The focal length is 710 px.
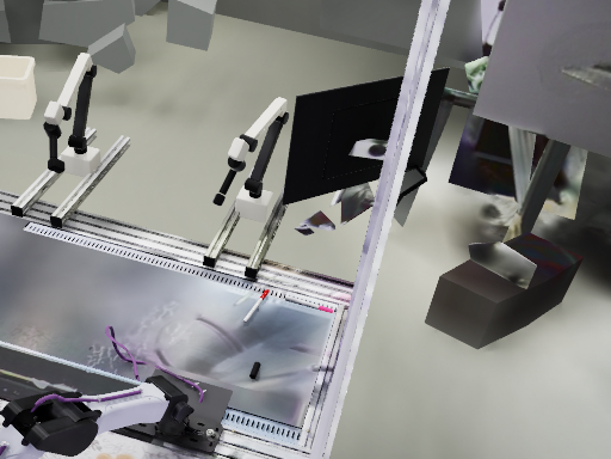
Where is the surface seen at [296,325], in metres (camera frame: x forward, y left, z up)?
(1.719, 0.022, -0.232)

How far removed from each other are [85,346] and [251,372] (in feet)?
1.232

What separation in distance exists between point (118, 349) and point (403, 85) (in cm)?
89.2

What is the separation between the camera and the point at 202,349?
162.6cm

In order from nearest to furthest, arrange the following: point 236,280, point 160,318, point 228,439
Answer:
1. point 228,439
2. point 160,318
3. point 236,280

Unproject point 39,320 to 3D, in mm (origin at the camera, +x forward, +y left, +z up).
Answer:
(1629, 607, -209)

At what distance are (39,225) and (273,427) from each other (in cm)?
85.2

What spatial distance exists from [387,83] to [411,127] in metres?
0.153

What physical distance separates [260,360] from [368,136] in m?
0.595

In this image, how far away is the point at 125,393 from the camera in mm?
1248

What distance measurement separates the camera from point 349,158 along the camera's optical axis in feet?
4.400

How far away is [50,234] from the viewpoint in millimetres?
1863

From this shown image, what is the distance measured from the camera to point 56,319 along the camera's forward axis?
1.638 meters

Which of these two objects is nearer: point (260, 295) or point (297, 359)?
point (297, 359)

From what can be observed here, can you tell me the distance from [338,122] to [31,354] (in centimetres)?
85.1

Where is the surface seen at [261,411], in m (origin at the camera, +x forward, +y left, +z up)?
(1.517, 0.093, -0.387)

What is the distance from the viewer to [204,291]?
5.803ft

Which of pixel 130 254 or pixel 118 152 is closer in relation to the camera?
pixel 130 254

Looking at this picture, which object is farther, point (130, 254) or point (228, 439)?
point (130, 254)

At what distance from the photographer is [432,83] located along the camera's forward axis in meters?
1.347

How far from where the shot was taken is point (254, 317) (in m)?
1.723

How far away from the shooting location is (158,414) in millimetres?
1316

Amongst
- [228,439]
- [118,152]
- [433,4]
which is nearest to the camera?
[433,4]
